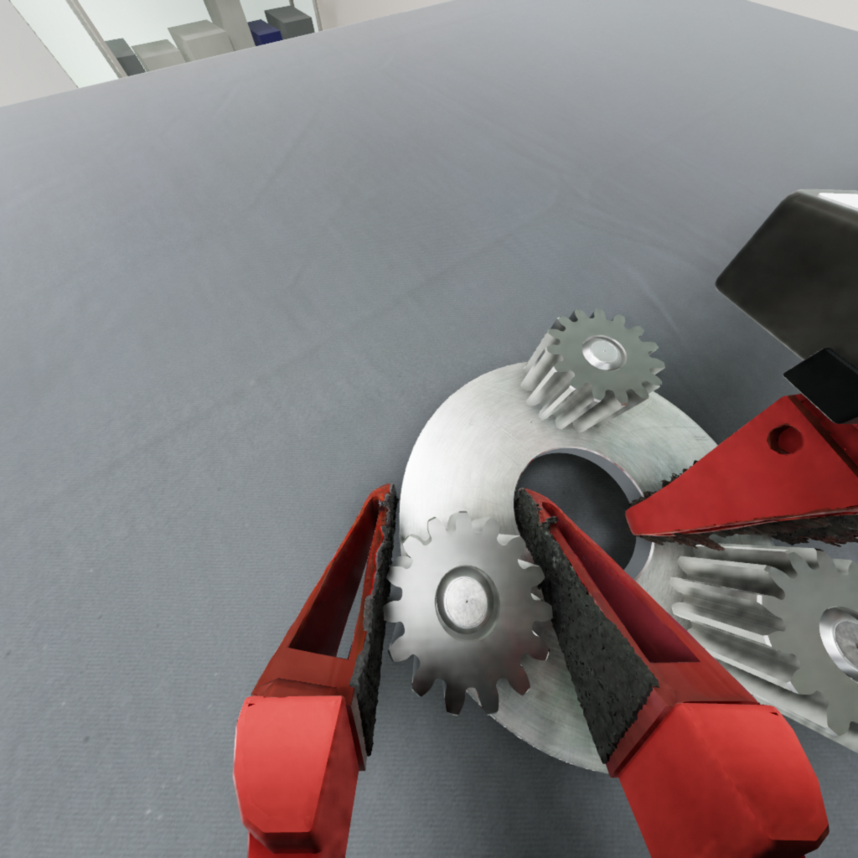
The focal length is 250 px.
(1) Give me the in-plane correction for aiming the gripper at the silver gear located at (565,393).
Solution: It needs 37 mm to the right and 42 mm up.
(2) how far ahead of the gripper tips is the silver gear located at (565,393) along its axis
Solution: About 5 mm along the axis.
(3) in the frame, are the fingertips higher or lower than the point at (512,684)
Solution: In the frame, the fingertips appear higher than the point at (512,684).
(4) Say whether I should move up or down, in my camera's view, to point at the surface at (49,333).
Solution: Move up in the image.
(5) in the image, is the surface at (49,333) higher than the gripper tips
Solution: Yes.
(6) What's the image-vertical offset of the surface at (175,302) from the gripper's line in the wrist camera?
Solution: Approximately 76 mm up.
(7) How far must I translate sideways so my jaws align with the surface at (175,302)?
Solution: 176 mm to the left, more or less.
